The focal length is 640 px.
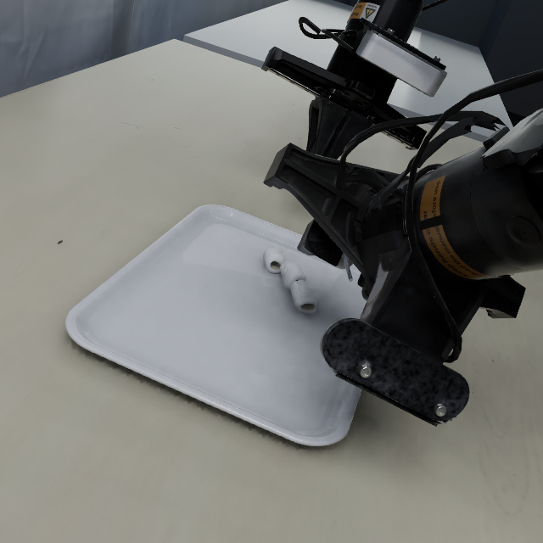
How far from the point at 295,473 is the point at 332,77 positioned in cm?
34.9

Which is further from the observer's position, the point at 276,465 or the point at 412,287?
the point at 276,465

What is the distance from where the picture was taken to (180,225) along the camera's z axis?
0.549 m

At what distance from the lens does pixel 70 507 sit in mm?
306

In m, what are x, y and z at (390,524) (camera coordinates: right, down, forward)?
(0.065, 0.139, 0.349)

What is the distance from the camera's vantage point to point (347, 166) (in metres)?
0.339

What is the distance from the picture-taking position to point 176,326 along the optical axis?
0.439m

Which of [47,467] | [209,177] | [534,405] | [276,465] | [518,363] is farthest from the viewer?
[209,177]

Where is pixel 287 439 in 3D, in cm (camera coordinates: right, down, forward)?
(0.9, 9.7, 36.8)

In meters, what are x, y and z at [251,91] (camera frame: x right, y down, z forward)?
(-0.032, -0.293, 1.036)

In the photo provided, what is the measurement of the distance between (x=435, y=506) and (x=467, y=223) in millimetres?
193

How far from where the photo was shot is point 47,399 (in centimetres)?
36.0

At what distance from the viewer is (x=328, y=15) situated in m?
1.999

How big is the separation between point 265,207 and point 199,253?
148mm

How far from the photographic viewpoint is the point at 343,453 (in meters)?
0.386

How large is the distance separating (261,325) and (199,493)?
156mm

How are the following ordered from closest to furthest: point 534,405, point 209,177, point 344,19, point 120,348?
point 120,348 → point 534,405 → point 209,177 → point 344,19

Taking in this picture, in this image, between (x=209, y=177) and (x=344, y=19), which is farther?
(x=344, y=19)

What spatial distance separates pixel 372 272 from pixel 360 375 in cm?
6.2

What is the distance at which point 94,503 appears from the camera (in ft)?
1.021

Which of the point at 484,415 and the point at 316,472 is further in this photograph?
the point at 484,415

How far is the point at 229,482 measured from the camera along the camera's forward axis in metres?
0.344

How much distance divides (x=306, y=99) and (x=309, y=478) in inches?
32.71
